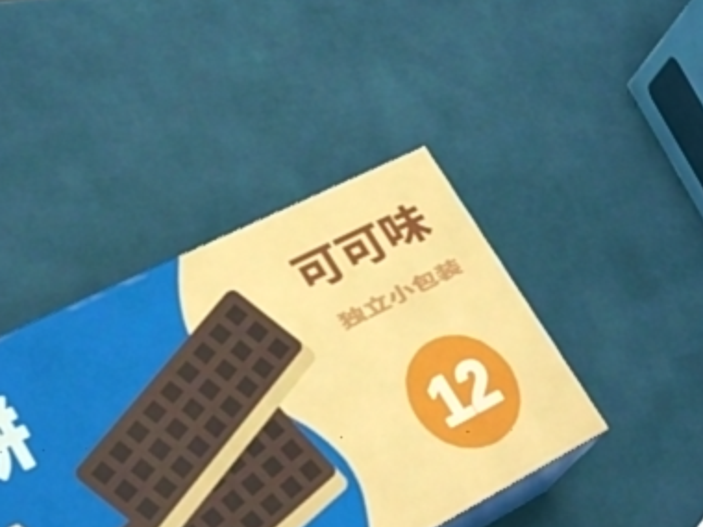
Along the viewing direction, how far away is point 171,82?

0.60 m

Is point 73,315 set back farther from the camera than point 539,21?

No

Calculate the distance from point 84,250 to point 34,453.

0.10 m

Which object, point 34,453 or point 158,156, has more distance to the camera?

Point 158,156

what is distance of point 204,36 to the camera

0.61 m

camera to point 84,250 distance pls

0.57 m

